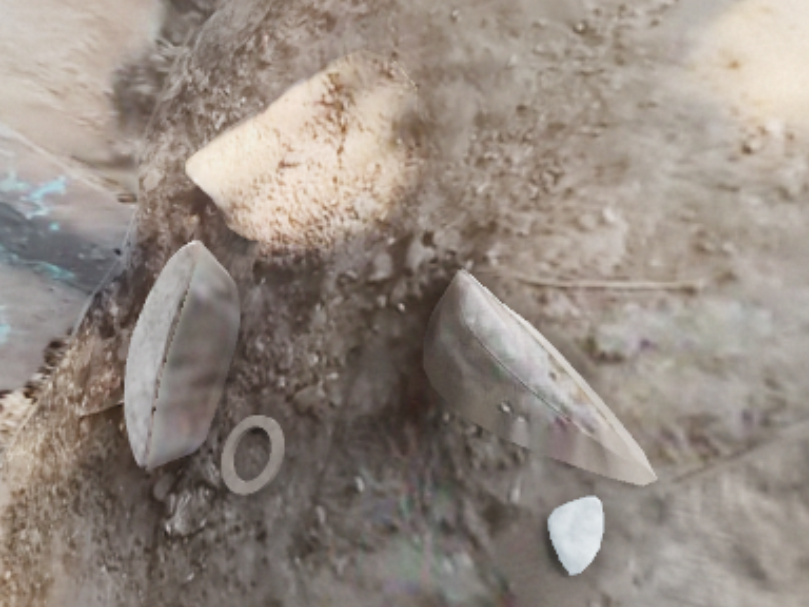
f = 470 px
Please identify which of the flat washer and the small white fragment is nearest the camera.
The small white fragment.
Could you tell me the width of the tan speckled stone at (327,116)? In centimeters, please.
11.6 cm.
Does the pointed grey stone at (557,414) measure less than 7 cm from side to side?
Yes.
